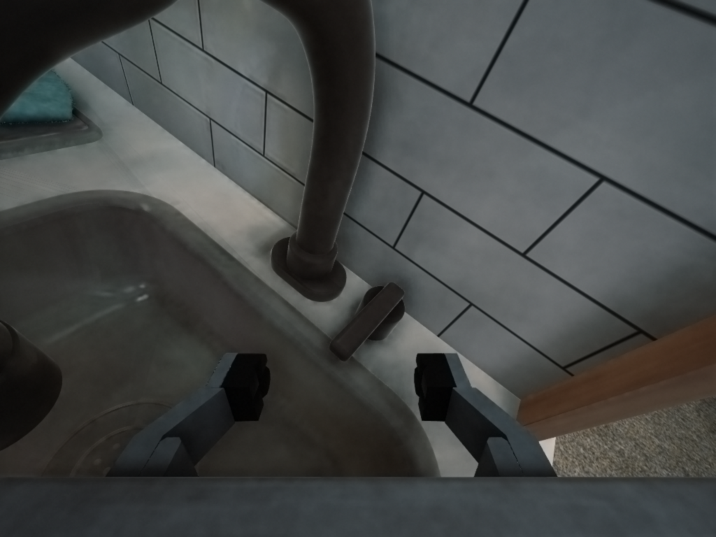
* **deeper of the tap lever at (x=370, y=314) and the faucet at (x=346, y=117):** the tap lever
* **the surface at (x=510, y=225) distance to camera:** 11.1 centimeters
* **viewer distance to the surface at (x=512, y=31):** 8.3 centimeters
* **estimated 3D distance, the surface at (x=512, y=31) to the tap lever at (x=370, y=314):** 10.7 centimeters
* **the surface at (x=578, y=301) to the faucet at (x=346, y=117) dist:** 11.0 centimeters
